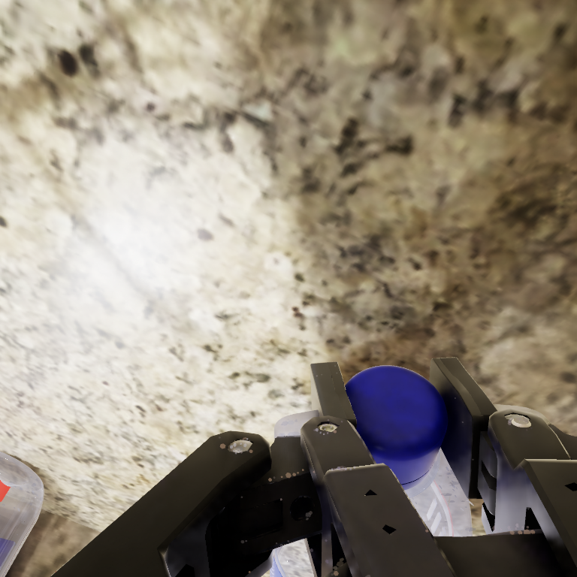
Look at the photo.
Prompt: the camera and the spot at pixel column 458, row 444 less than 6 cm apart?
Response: no

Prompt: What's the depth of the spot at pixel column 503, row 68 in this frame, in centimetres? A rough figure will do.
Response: That's 12 cm.

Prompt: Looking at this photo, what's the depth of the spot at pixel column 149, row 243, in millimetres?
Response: Close to 186 mm.

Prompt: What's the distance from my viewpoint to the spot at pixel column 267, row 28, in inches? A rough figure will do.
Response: Looks like 5 in.

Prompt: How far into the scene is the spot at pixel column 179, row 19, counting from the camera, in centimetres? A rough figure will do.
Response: Its depth is about 13 cm.

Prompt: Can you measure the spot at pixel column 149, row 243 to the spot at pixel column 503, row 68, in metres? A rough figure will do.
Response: roughly 0.12 m

